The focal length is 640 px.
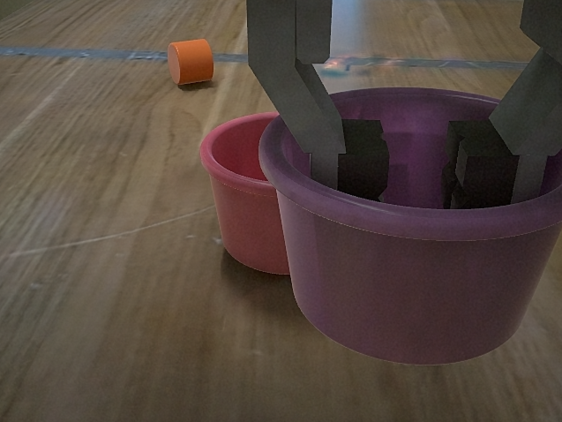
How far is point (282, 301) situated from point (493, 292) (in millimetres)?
132

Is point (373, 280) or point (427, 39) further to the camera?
point (427, 39)

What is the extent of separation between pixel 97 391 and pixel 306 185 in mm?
124

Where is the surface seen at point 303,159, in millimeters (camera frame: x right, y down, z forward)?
(5, -11, 140)

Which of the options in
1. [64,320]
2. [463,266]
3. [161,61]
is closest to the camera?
[463,266]

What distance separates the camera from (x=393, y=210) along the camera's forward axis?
0.099 m

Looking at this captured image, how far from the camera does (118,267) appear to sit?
0.253 m

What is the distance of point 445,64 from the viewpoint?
0.474m

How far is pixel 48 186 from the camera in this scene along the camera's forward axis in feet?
1.013

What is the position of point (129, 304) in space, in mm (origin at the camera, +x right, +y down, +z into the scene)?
(-55, 34, 233)

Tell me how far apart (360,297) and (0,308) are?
165 millimetres

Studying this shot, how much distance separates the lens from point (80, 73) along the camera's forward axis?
0.450 metres

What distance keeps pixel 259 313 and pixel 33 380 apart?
0.253 ft

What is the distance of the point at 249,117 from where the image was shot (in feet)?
0.880

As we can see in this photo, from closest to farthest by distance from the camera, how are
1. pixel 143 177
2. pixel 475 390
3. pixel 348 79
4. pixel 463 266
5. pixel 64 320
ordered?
pixel 463 266
pixel 475 390
pixel 64 320
pixel 143 177
pixel 348 79

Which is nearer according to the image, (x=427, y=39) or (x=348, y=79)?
(x=348, y=79)

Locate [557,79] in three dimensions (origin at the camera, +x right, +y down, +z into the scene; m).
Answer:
(0.049, -0.023, 0.114)

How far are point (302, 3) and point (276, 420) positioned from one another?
127 millimetres

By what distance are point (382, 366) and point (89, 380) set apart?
93mm

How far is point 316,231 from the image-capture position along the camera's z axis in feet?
0.368

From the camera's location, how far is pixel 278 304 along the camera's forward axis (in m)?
0.234

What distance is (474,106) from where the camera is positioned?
5.65 inches

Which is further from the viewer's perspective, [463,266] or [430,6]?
[430,6]
